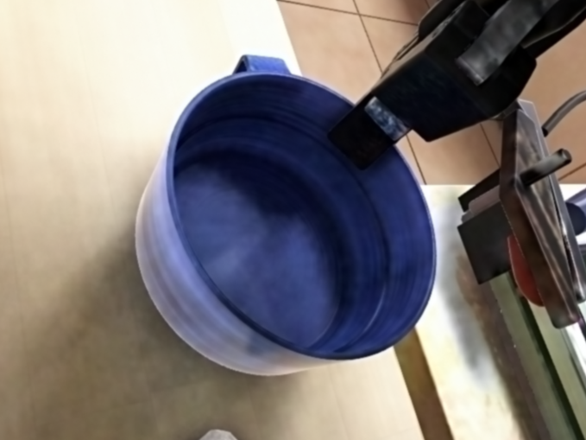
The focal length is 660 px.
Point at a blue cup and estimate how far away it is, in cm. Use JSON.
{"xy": [218, 214], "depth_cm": 26.2}
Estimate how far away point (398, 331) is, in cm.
22.4
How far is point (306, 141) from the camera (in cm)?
27.8
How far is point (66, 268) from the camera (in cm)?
25.0
